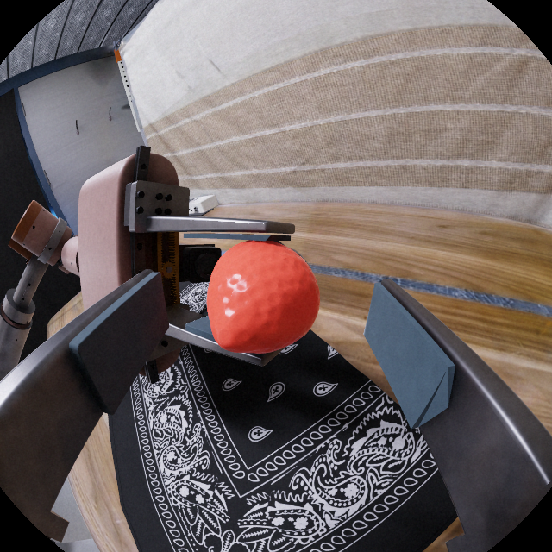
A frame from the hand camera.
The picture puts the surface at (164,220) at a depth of 4.0 inches.
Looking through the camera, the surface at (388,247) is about 13.8 inches away.
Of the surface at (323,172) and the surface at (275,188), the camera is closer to the surface at (323,172).
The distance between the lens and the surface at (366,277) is 12.2 inches.
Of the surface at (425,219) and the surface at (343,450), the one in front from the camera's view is the surface at (343,450).
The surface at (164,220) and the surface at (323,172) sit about 19.6 inches from each other.
